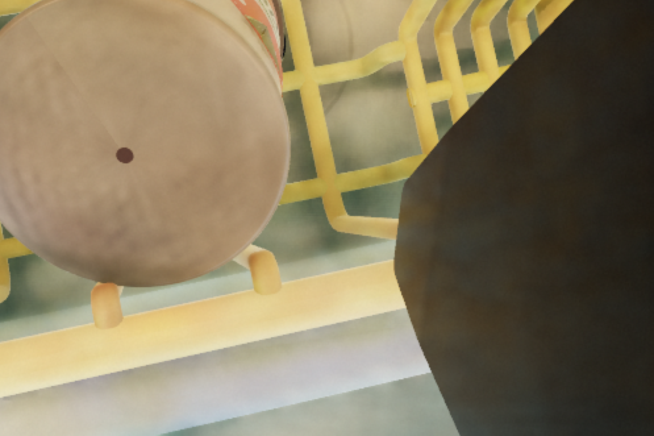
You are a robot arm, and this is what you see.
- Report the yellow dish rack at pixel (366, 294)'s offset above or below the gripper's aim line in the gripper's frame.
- 2.3 cm down.
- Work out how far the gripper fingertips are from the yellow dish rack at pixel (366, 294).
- 4.3 cm.
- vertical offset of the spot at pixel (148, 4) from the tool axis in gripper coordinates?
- 2.1 cm up.
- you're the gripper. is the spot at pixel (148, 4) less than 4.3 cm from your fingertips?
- Yes.
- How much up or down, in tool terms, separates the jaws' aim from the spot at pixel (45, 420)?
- 4.0 cm down.
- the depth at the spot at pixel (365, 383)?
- 12.0 cm.
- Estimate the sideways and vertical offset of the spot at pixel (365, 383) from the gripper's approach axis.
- 3.3 cm right / 3.9 cm down.
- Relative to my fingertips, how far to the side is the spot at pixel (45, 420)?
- 1.8 cm left.
